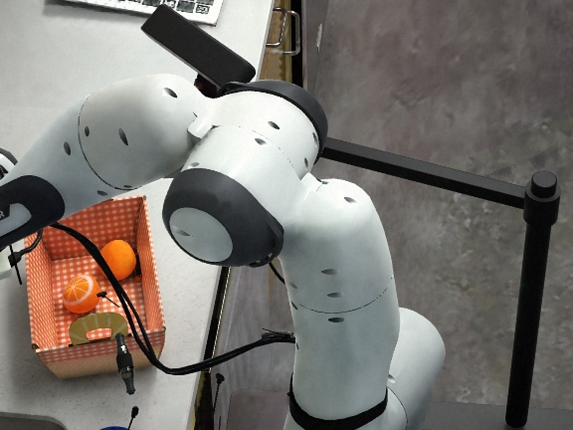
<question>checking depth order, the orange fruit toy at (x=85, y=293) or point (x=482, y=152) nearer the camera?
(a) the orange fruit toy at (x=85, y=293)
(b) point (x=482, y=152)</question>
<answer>(a)</answer>
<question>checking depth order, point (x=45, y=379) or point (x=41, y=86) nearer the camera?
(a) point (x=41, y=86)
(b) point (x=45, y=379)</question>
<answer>(b)</answer>
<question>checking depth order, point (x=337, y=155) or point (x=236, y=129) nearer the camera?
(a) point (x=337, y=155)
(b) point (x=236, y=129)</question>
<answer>(b)</answer>
